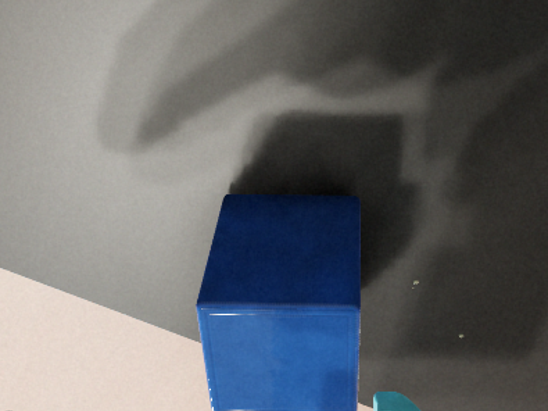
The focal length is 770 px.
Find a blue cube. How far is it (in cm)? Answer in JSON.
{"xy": [261, 354], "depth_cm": 14.0}
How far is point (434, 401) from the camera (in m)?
0.200
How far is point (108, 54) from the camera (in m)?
0.143
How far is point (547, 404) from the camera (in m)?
0.200
